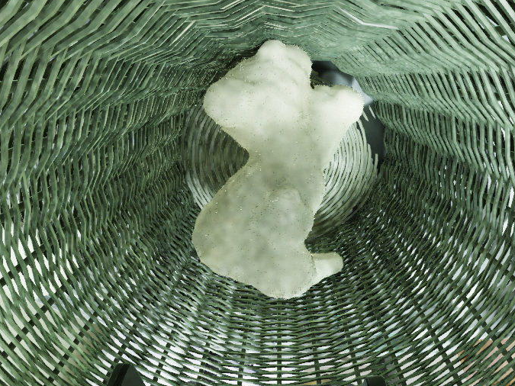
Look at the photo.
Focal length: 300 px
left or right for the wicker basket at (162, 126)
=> Left
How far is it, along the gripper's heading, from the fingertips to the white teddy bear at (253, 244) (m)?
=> Approximately 0.074 m
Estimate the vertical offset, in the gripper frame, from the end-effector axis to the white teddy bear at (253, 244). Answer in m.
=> 0.010 m up
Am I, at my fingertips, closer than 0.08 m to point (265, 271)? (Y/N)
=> Y
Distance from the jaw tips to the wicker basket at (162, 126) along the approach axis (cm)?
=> Approximately 13.2 cm
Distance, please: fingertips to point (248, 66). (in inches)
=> Approximately 5.8 in
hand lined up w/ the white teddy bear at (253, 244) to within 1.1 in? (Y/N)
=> Y
